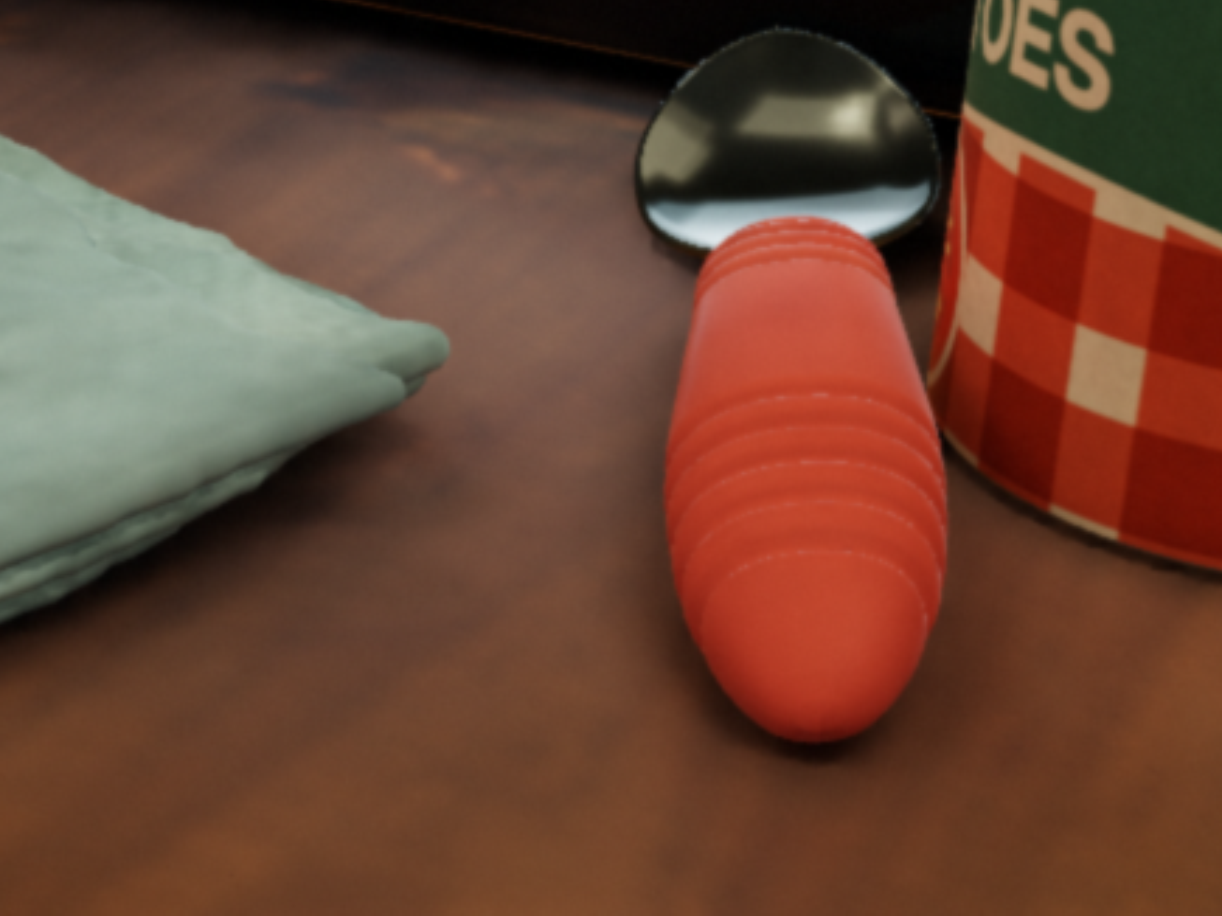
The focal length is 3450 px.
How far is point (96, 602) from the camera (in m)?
0.271
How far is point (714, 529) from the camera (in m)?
0.267
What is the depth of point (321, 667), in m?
0.265
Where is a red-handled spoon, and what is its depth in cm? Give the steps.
Pixel: (838, 394)
Edges: (677, 385), (921, 381)
Apparent span = √((921 − 677)² + (385 − 381)²) = 244 px
Real span ≈ 2.0 cm
Distance = focal length × real span ÷ apparent span = 3450 × 2.0 ÷ 244 = 28.3 cm
